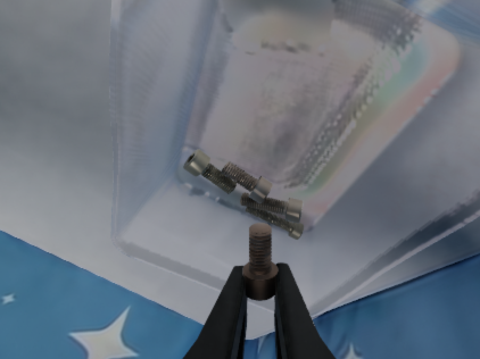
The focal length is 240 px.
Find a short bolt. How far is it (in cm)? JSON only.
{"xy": [259, 192], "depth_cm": 12.5}
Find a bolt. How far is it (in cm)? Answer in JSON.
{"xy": [259, 235], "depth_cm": 8.2}
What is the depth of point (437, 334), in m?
0.144
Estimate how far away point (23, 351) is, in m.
0.215
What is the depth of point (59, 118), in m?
0.142
